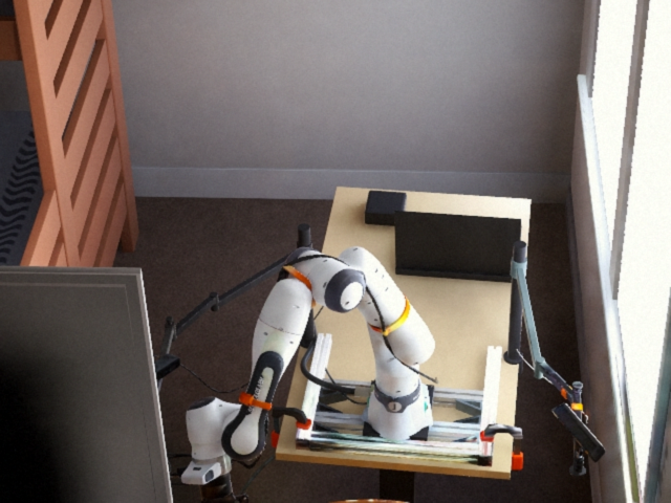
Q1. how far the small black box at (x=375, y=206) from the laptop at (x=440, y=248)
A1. They're about 0.35 m apart.

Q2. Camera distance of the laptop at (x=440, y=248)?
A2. 4.73 m or so.

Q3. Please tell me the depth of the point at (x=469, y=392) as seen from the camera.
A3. The camera is 4.38 m from the point at (x=469, y=392).

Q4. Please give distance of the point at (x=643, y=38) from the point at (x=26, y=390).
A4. I'd say 1.94 m.

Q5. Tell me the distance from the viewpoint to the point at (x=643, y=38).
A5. I'd estimate 4.09 m.

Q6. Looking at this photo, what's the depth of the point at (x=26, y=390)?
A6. Close to 2.90 m.

